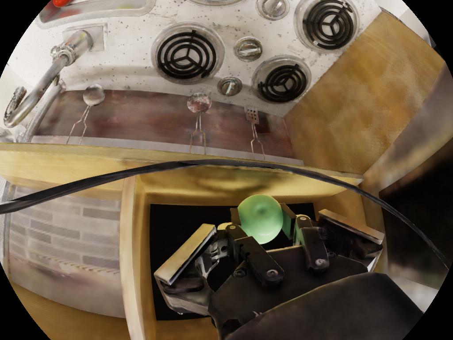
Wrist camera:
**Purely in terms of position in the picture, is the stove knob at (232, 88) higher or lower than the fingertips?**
Higher

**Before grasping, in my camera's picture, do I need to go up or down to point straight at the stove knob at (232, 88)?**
Up

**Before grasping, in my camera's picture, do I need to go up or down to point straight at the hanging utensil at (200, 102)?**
Up

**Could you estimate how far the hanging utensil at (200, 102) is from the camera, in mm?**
273 mm

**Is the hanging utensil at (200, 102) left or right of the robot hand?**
Left

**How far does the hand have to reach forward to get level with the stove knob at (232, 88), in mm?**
186 mm

